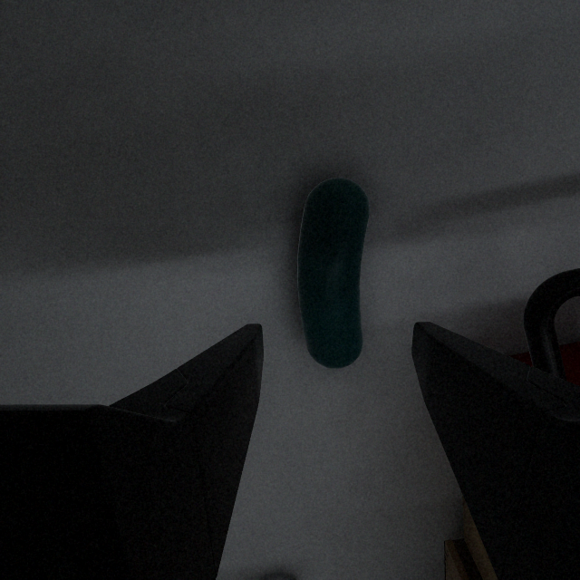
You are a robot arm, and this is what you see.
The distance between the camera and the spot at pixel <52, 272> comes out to 157 millimeters.
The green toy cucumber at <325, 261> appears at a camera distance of 134 millimeters.
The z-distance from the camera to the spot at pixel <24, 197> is 145 millimeters.
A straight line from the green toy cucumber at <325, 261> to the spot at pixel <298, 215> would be 29 millimeters long.
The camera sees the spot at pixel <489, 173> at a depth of 151 millimeters.
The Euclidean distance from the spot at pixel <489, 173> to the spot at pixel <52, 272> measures 175 millimeters.
